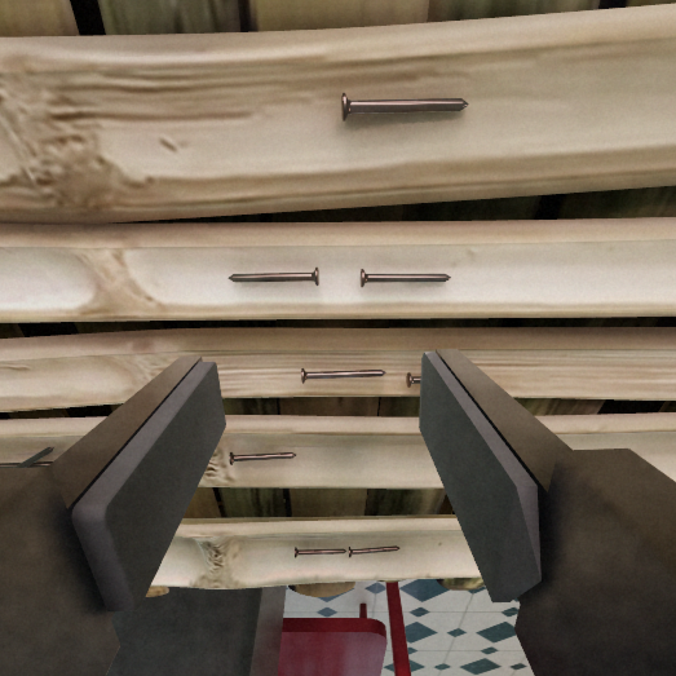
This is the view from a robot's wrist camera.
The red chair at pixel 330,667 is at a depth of 0.781 m.
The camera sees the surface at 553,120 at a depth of 0.084 m.
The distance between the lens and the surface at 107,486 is 0.039 m.
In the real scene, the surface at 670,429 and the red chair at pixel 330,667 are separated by 0.978 m, point to point.
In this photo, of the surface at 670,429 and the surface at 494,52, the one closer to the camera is the surface at 494,52.
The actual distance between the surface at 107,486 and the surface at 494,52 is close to 0.089 m.
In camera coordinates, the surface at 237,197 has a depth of 0.087 m.
